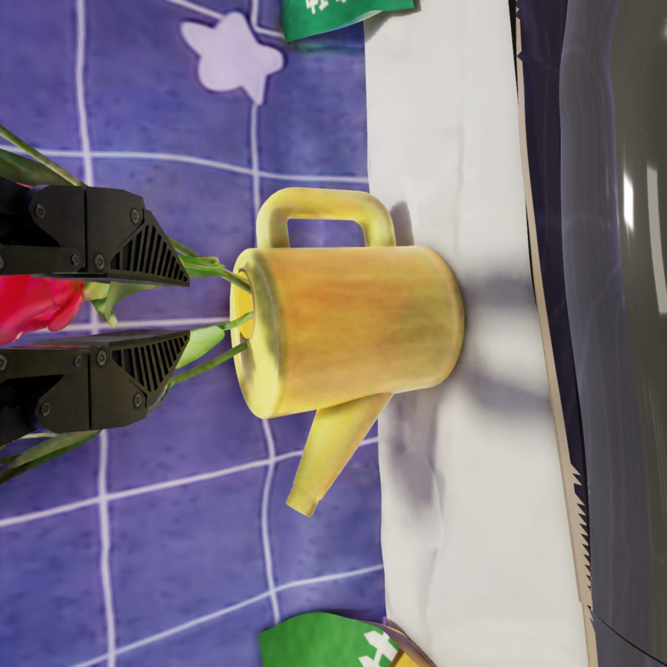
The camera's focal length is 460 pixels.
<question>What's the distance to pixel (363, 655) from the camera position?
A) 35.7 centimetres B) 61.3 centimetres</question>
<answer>A</answer>
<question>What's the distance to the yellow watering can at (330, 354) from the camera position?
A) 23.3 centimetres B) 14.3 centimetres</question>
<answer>A</answer>
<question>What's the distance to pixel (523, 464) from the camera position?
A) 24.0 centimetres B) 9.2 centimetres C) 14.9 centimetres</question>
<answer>A</answer>
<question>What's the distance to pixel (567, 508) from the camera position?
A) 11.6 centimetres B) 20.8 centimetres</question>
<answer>B</answer>
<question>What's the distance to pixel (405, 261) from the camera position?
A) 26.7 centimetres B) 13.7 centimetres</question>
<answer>A</answer>
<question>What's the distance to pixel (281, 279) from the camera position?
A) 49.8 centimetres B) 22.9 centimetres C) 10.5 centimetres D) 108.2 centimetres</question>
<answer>B</answer>
